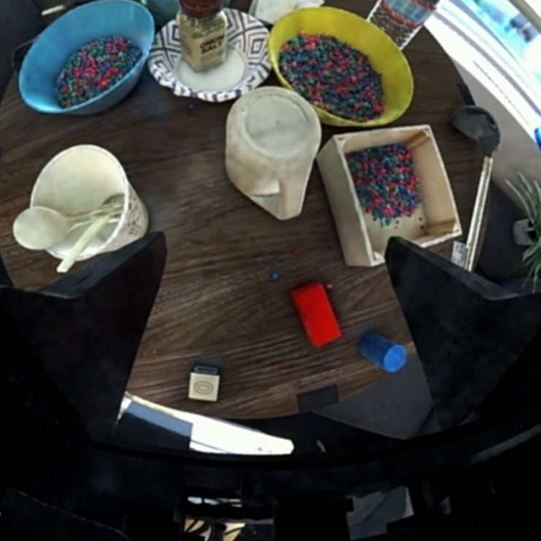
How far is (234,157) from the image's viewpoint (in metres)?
0.227

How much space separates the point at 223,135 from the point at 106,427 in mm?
309

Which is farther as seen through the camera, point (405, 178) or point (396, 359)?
point (405, 178)

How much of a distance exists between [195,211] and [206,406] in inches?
8.70

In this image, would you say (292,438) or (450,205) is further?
(292,438)

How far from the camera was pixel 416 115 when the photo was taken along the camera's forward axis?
0.344m

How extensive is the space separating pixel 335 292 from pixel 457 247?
198 millimetres

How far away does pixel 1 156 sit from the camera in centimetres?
25.5

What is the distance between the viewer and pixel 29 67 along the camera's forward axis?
0.206 m

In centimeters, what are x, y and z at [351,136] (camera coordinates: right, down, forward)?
(8.2, -13.1, 26.3)

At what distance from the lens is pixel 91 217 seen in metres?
0.224

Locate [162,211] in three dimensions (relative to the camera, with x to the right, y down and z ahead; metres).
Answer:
(-0.116, -0.062, 0.297)

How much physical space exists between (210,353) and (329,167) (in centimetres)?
23.7

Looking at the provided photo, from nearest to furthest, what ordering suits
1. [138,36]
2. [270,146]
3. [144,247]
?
1. [144,247]
2. [270,146]
3. [138,36]

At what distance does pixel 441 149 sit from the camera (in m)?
0.352

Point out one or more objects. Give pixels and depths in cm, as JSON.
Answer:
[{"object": "red block", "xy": [324, 329], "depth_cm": 29.7}, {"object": "blue bowl", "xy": [64, 80], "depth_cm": 25.2}, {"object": "light brown box", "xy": [390, 164], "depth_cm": 32.1}, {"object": "yellow bowl", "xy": [348, 58], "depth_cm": 30.5}, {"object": "cream spoon", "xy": [38, 233], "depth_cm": 16.3}]

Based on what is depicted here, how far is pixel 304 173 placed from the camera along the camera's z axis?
0.727 feet

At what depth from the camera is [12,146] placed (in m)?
0.258
